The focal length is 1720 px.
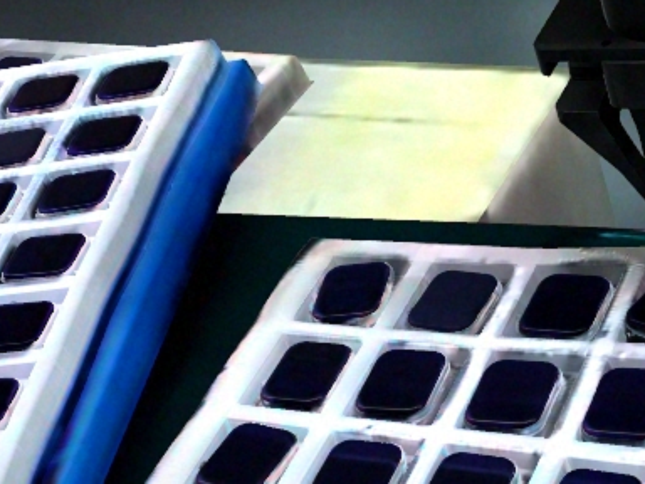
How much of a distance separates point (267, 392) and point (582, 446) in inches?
6.45

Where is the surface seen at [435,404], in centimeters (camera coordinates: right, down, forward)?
(5.2, 7.4, 79.1)

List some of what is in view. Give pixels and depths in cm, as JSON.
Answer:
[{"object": "blue tray", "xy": [99, 429], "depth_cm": 85.2}]

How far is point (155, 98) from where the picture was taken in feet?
3.376

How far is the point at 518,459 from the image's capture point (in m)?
0.739

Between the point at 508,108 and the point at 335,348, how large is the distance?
732mm

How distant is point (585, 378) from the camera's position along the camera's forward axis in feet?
2.486

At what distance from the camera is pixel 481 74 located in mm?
1580

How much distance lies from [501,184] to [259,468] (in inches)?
27.70

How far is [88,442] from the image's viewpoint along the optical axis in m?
0.841

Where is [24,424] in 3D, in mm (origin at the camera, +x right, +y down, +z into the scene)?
(-141, 86, 820)

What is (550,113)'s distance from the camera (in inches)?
59.22

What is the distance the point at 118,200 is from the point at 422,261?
184 millimetres

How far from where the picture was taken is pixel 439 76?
1.600 m

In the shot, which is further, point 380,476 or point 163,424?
point 163,424

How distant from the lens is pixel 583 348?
773 millimetres

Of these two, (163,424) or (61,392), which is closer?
(61,392)

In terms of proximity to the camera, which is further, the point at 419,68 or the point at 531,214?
the point at 419,68
